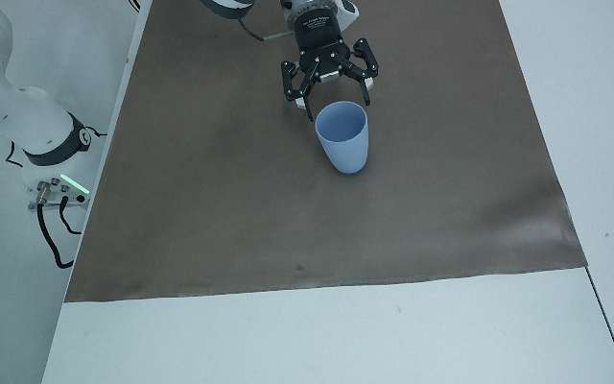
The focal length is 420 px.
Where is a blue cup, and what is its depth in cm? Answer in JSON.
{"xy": [340, 129], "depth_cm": 68.6}
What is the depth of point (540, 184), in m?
0.616
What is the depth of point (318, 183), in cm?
70.4
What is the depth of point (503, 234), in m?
0.588
